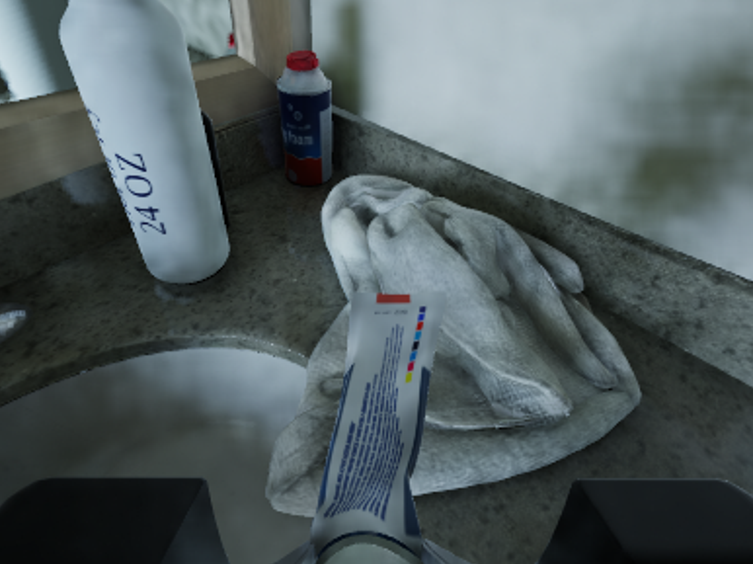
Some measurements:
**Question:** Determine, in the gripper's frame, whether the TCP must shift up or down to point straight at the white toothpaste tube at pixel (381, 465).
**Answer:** up

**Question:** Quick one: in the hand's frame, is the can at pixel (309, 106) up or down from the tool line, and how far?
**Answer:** up 152 millimeters

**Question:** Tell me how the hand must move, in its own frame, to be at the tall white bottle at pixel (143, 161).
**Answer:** left 156 millimeters / up 107 millimeters / forward 214 millimeters

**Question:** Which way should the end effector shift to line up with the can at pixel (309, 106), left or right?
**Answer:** left

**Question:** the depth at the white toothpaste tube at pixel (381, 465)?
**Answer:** 157 millimeters

